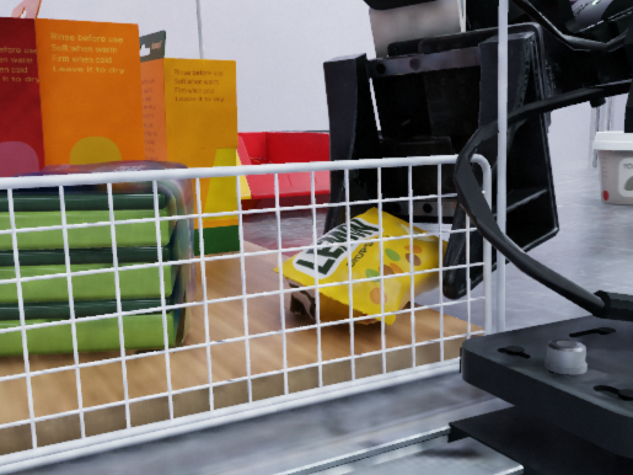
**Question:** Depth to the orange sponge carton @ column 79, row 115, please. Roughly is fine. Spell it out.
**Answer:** thirty-seven centimetres

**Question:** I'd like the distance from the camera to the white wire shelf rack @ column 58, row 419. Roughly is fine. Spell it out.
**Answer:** twenty centimetres

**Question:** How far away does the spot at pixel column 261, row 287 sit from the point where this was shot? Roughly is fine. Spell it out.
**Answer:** thirty-five centimetres

